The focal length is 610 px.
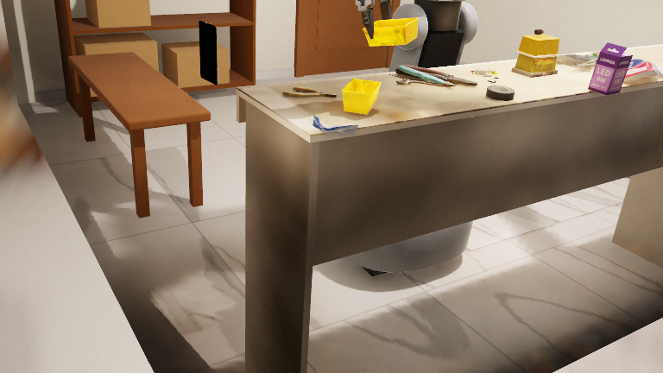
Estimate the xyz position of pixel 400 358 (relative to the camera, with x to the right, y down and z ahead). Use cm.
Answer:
(21.2, 52.5, 187.2)

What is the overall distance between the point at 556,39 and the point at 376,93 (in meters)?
0.65

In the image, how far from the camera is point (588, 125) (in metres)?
1.72

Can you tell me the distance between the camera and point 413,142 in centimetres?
138.2

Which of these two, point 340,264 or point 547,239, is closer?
point 340,264

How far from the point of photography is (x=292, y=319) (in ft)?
4.72

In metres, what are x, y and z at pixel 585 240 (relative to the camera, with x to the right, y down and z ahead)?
(1.088, 0.231, 2.626)

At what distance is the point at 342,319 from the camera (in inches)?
79.82

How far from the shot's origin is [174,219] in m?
2.57

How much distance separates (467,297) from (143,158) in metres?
1.37

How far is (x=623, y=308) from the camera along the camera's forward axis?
7.166 feet

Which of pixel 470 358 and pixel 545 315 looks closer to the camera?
pixel 470 358

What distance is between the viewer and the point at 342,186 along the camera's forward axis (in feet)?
4.33

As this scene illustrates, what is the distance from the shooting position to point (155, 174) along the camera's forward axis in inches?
116.57

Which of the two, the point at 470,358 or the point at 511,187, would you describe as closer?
the point at 511,187

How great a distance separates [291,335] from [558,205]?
1.89 metres

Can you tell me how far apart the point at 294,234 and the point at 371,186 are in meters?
0.20
